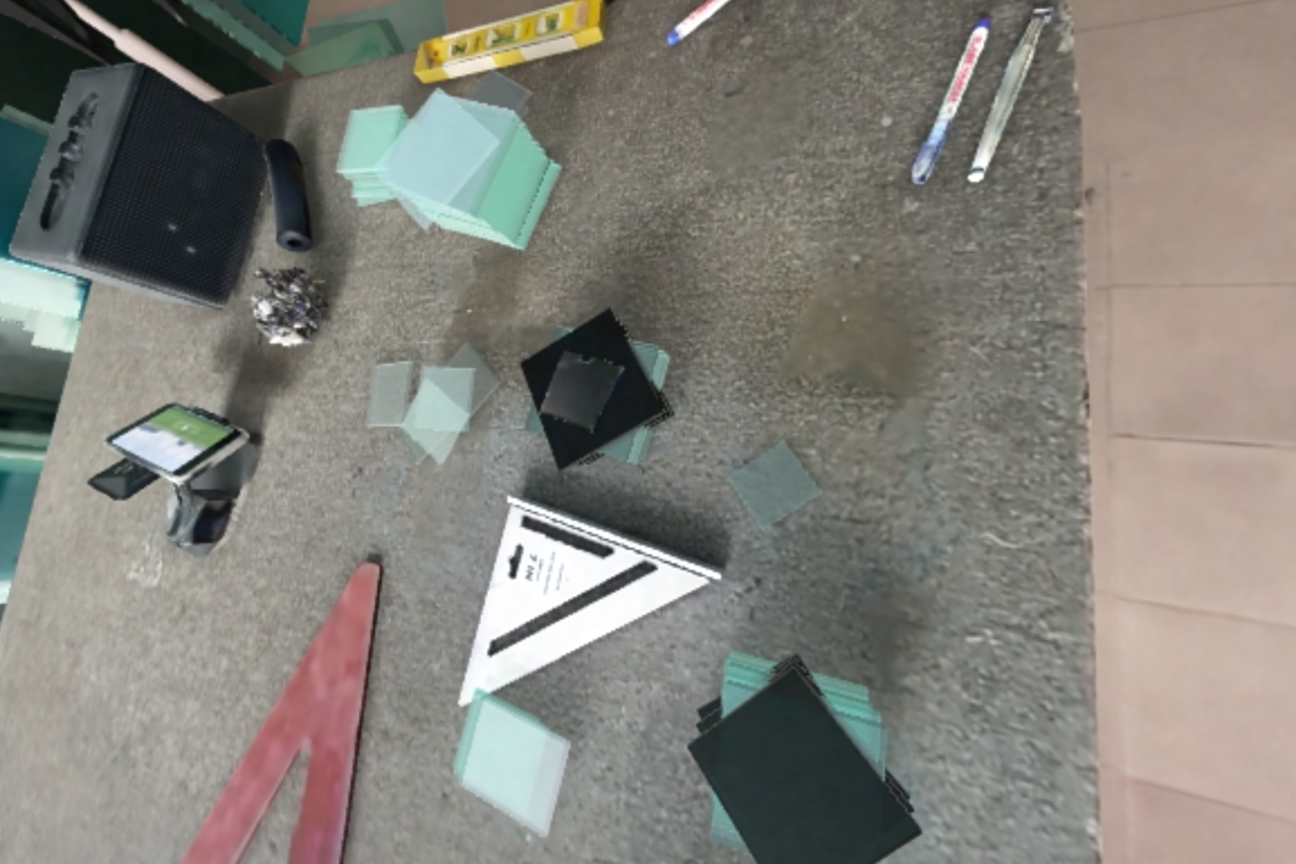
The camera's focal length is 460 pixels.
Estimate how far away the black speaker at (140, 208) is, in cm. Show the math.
Physical span ≈ 24.1 cm
Opposite edges: (116, 286), (179, 85)
Apparent span = √((179 - 116)² + (286 - 85)²) = 211 px
Distance from the camera = focal length · physical span / apparent span = 460 · 24.1 / 211 = 52.5 cm
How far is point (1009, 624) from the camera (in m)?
0.301
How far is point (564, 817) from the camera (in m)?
0.373
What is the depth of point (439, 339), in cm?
49.2
